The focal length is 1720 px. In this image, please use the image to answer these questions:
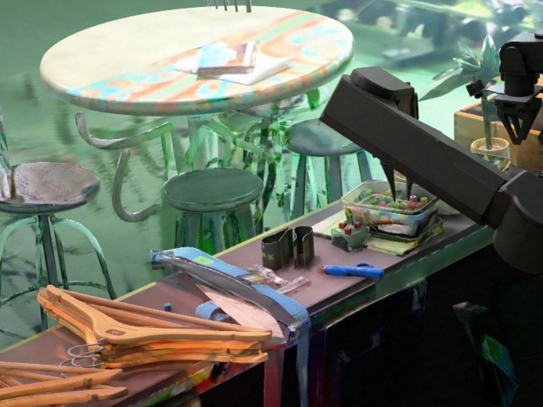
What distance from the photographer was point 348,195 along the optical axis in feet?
10.679

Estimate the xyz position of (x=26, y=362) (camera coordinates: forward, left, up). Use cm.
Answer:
(285.3, 40.7, -26.4)

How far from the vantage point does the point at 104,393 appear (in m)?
2.651

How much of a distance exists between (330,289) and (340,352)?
11.8 cm

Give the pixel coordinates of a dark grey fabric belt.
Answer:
(218, 278)

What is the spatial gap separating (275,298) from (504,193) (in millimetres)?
505

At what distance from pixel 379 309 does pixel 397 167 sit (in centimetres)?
40.7

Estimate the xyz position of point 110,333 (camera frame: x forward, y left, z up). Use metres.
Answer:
(2.789, 0.261, -0.210)

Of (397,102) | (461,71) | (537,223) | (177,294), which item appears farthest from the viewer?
(461,71)

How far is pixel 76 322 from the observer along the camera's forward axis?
9.532ft

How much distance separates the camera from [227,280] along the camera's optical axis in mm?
3025

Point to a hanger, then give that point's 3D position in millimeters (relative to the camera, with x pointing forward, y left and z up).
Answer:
[99,394], at (2647, 265, -295)

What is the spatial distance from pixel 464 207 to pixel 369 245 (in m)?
0.482

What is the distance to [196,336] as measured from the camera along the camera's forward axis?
2.780 metres

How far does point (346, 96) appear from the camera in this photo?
281.0 cm

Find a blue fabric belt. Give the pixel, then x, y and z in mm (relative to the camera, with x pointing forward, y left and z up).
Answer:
(194, 255), at (3125, 140, -95)

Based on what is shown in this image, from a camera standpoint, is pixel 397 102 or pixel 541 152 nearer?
pixel 397 102

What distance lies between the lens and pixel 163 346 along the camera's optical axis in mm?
2810

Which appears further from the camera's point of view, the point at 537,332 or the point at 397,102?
the point at 537,332

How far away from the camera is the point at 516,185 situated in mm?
2694
